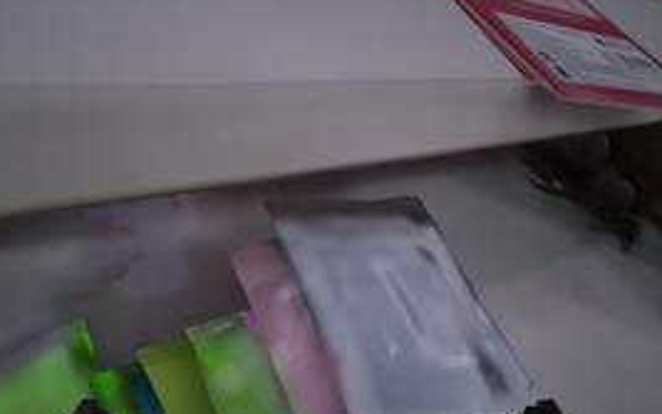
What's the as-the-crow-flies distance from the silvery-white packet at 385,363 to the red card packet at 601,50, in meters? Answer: Approximately 0.203 meters
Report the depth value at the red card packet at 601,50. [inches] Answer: Approximately 11.4 inches
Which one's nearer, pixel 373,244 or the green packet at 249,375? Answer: The green packet at 249,375
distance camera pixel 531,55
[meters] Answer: Approximately 0.239 meters
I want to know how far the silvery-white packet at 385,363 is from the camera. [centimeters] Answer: Approximately 18.5 centimeters
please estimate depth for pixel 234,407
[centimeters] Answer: Approximately 17.6 centimeters
